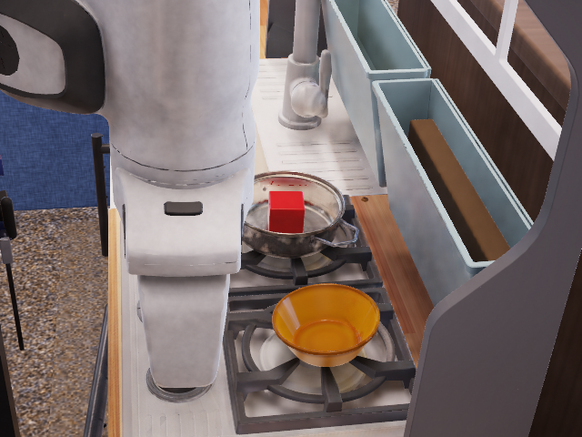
d(the faucet spout at <302, 34>, the orange bowl at <336, 314>) (cm): 37.2
d(point <329, 218>, point <512, 169>) (cm): 25.7
d(point <376, 145>, point <105, 140>) (cm): 96.0
d(point <501, 54>, point <574, 76>) (cm): 15.5
nearer of the faucet spout at <302, 34> and the orange bowl at <336, 314>: orange bowl
camera depth of point <574, 76> (cm): 45.8
